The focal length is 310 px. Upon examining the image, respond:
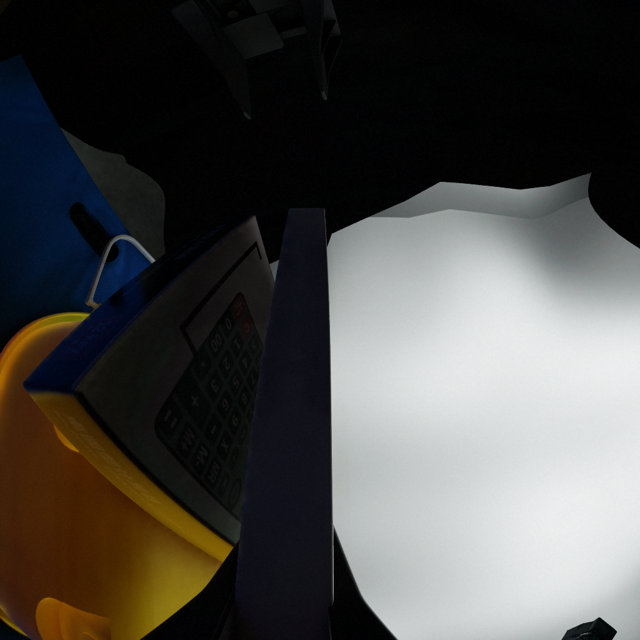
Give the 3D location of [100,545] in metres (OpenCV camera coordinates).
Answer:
(-0.090, 0.093, 0.082)

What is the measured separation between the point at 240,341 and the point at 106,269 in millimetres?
197

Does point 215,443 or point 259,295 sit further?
point 259,295

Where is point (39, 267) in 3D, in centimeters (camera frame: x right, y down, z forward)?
(-21.6, -4.1, 16.9)

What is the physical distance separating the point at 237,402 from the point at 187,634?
102 mm

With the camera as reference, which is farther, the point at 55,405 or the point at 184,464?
the point at 184,464

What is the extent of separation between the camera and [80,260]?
8.26 inches

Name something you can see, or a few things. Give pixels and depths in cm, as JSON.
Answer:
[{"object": "box", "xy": [292, 581], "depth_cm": 4.4}]

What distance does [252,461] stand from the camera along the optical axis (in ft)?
0.206

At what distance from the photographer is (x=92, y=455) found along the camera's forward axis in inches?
2.99

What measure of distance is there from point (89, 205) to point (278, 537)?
29.9 cm

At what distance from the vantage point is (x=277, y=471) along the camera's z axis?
0.061m

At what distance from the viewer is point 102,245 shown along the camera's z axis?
238 millimetres

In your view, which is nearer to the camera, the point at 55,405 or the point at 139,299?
the point at 55,405

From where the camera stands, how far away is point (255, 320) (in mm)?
157

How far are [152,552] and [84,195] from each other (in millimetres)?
279

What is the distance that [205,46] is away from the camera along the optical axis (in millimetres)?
167

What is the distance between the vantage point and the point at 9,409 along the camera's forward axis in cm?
11.3
